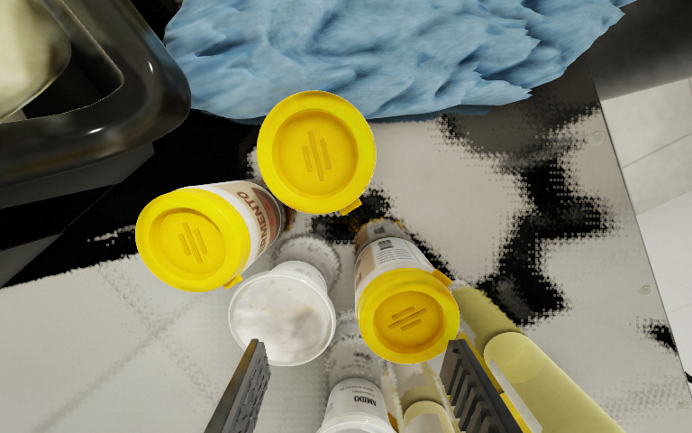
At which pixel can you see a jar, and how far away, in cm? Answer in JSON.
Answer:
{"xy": [390, 251], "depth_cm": 13.7}

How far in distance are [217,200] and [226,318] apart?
0.440ft

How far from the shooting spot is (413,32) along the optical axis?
0.11m

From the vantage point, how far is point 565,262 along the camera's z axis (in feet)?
0.55

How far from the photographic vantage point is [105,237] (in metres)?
0.17

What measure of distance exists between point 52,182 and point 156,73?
0.09 m

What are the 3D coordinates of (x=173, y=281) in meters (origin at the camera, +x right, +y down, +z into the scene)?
(-0.089, 0.034, 0.111)

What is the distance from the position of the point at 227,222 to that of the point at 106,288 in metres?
0.18

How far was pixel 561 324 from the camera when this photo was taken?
0.587ft

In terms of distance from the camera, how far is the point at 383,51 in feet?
0.39

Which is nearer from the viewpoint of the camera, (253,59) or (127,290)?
(253,59)

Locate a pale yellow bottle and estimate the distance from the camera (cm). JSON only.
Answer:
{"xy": [553, 413], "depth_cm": 12.6}

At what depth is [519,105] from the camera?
14.2cm

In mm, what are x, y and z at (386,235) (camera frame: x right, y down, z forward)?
(32, 15, 166)

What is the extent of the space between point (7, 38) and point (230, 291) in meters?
0.17

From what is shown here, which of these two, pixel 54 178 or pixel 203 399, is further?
pixel 203 399

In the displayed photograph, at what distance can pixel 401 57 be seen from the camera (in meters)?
0.12

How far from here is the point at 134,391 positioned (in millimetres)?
210

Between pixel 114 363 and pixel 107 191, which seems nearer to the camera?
pixel 107 191
